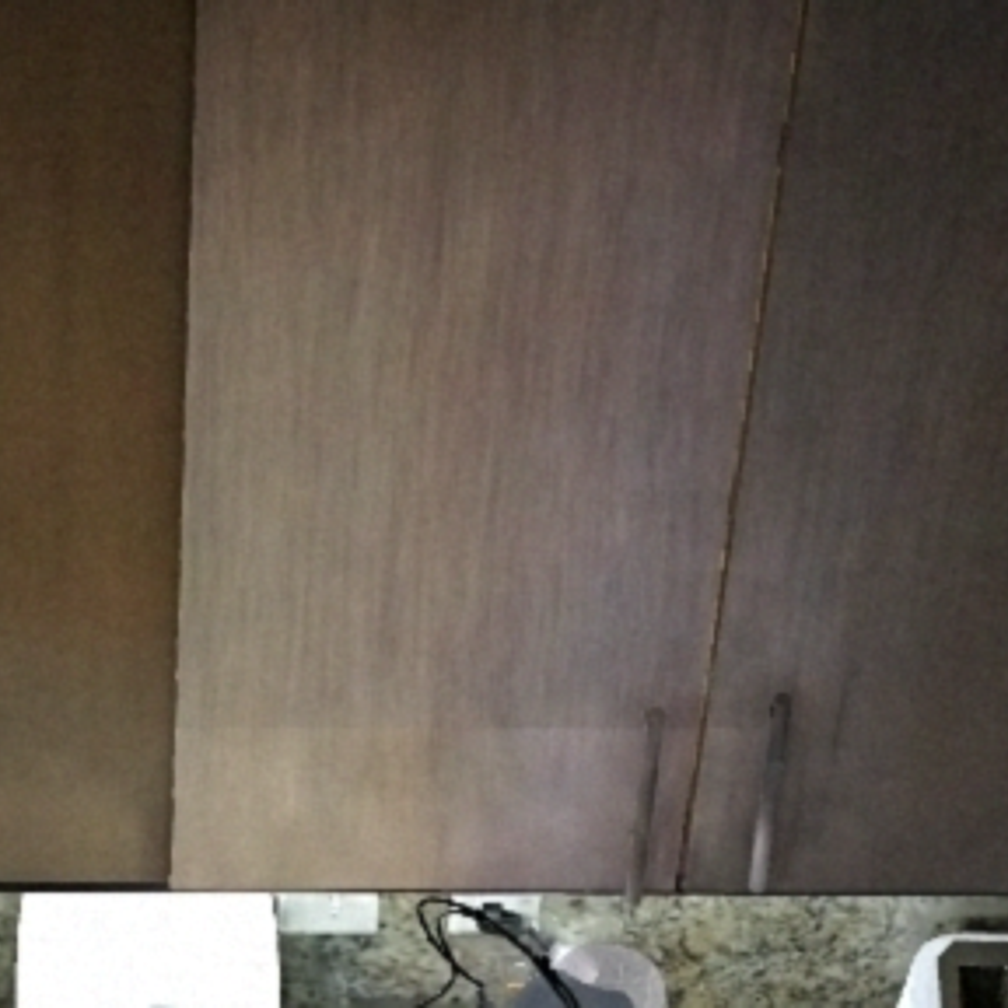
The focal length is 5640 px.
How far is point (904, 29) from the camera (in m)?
3.376
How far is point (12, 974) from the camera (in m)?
4.577
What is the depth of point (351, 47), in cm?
337.9
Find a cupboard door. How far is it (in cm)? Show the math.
Location: (523, 334)
Edge pixels: (185, 433), (734, 453)
Span in pixels = sqrt((734 - 185)^2 + (453 - 433)^2) = 549 px
Actual span ≈ 35.7 cm
Depth = focal length * actual span / span in pixels = 5640 * 35.7 / 549 = 366.8 cm
